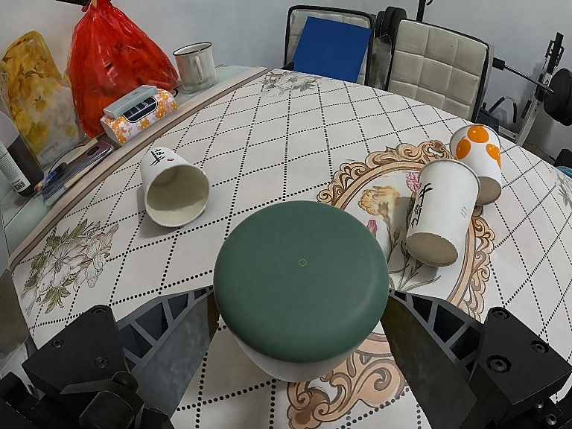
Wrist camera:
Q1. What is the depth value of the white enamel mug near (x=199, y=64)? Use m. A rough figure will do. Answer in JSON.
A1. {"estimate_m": 0.45}

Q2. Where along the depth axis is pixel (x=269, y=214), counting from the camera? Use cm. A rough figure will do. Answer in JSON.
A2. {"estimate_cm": 10}

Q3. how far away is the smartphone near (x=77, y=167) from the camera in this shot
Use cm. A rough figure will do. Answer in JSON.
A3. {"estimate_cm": 35}

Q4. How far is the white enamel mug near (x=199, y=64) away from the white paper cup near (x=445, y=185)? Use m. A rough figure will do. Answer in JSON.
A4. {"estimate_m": 0.49}

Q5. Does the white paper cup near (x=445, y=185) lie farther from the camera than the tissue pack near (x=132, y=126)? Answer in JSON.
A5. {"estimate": false}

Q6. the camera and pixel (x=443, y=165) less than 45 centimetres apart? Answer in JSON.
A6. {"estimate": true}

